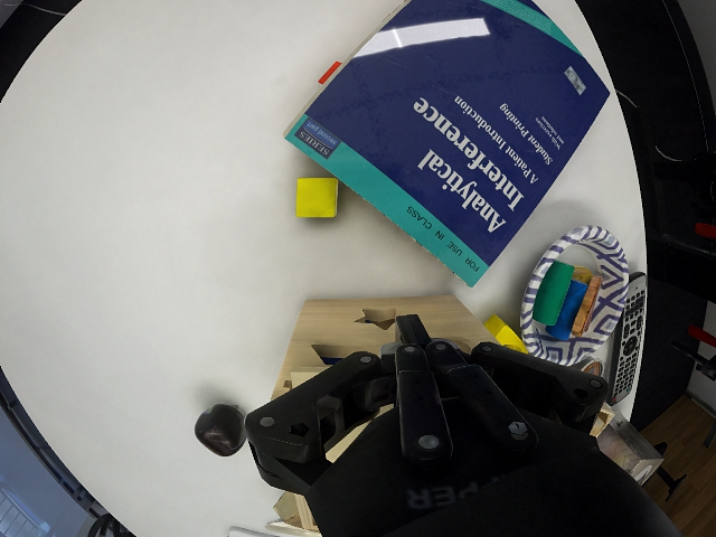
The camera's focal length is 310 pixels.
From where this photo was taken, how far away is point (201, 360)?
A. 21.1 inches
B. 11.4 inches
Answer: B. 11.4 inches
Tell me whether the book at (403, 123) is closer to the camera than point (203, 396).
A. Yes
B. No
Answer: A. Yes
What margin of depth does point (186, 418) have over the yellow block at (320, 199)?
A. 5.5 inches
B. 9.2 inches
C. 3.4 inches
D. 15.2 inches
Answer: C. 3.4 inches
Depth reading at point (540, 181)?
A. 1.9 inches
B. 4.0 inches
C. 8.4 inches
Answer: C. 8.4 inches
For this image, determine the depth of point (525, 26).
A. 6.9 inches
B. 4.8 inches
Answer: A. 6.9 inches
